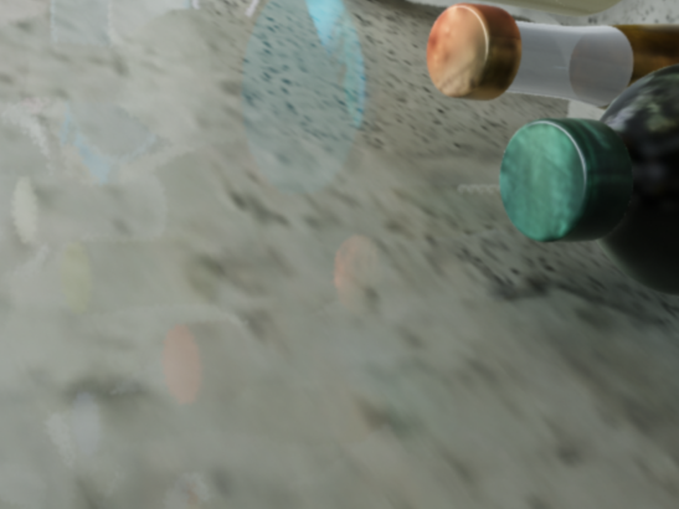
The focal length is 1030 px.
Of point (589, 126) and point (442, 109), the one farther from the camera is point (442, 109).
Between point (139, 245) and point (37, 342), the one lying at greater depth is point (139, 245).
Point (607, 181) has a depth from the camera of 9.7 inches.
